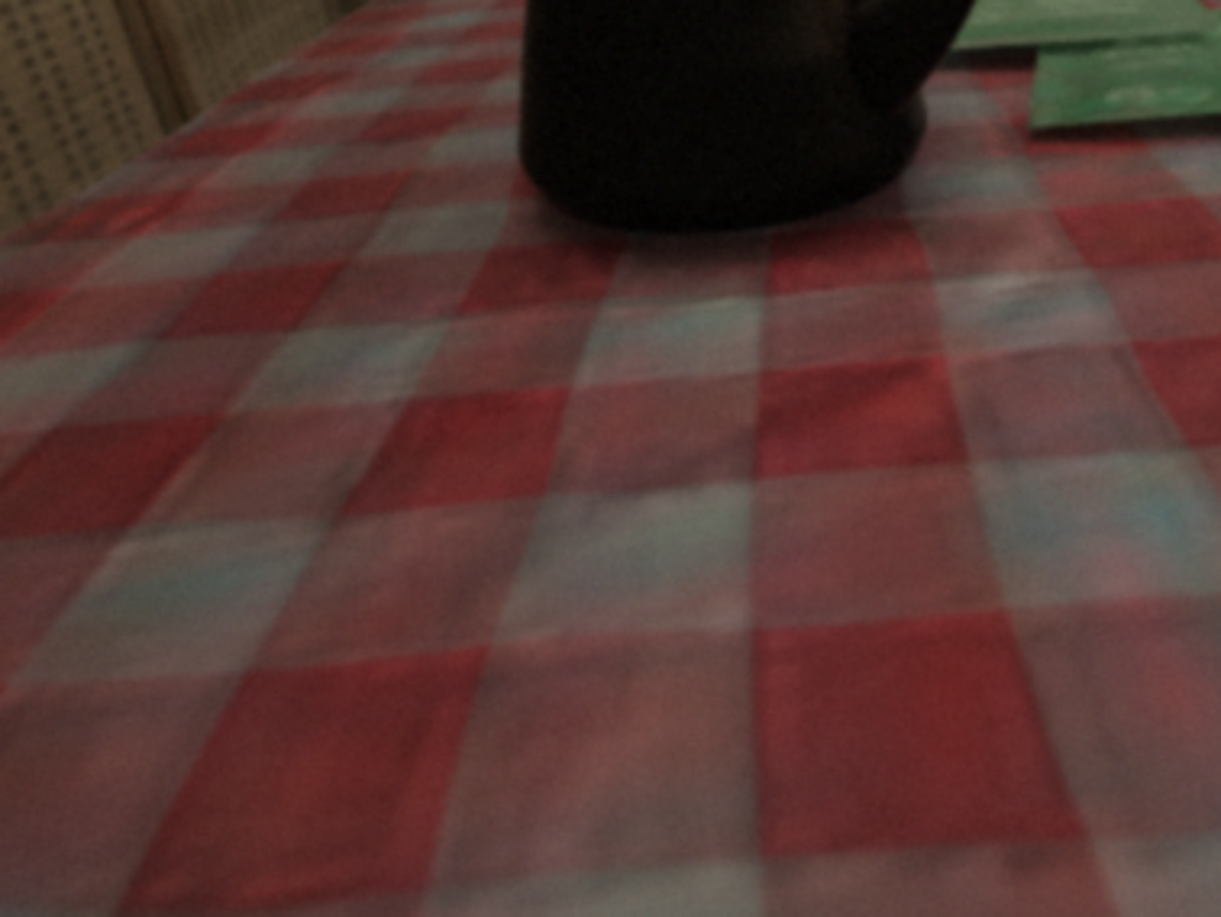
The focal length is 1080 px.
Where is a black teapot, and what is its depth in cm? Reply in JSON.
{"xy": [770, 27], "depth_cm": 21.1}
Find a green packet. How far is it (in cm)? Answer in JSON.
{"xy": [1086, 72], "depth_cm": 29.4}
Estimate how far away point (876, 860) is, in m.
0.101
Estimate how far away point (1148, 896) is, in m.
0.095
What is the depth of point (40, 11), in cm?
72.9
